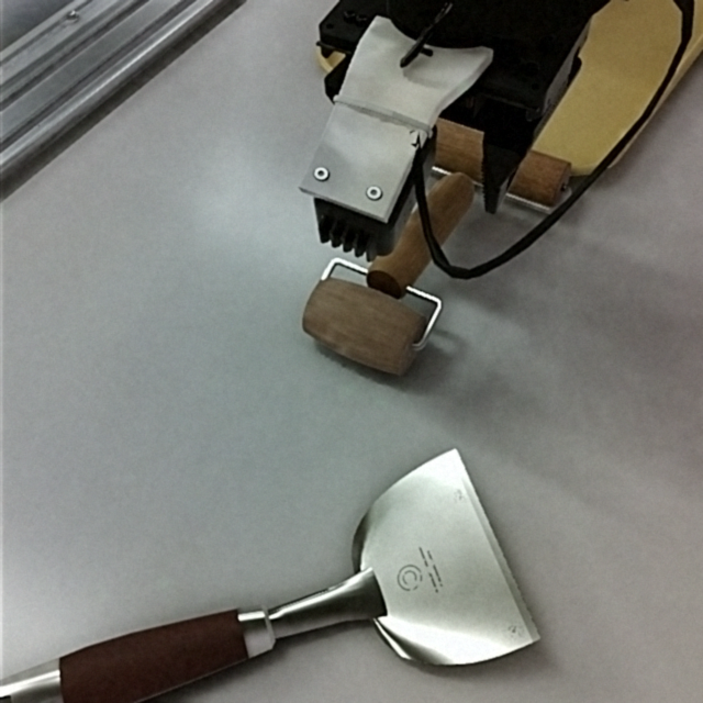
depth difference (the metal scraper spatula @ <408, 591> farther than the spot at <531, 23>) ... 10 cm
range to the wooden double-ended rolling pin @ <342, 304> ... 42 cm
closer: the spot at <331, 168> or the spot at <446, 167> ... the spot at <331, 168>
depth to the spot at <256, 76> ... 59 cm
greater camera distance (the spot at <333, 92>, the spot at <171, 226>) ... the spot at <171, 226>
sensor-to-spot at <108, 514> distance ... 40 cm
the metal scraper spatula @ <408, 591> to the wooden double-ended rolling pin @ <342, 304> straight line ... 14 cm
